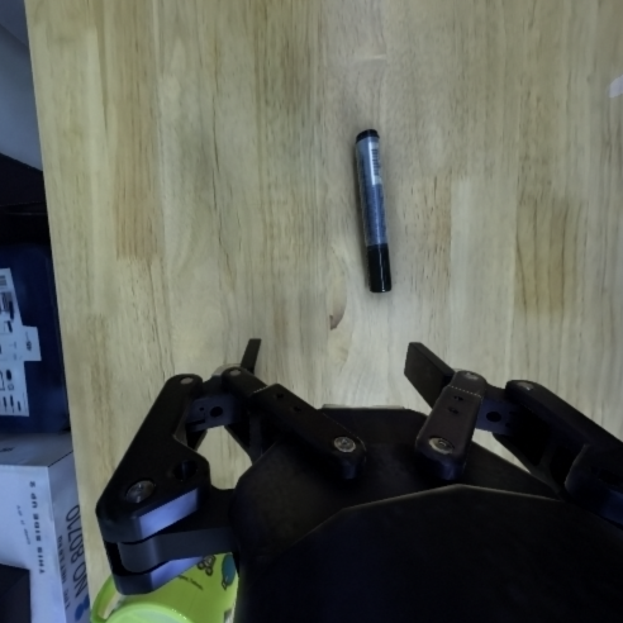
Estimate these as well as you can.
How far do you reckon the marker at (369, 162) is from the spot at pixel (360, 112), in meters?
Roughly 0.053 m.
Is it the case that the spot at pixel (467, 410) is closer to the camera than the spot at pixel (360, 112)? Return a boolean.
true
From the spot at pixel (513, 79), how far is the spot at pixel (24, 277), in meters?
Around 0.758 m.
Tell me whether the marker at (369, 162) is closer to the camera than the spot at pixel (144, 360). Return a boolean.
true
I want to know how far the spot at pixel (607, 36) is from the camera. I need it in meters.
Roughly 0.227 m from the viewpoint.
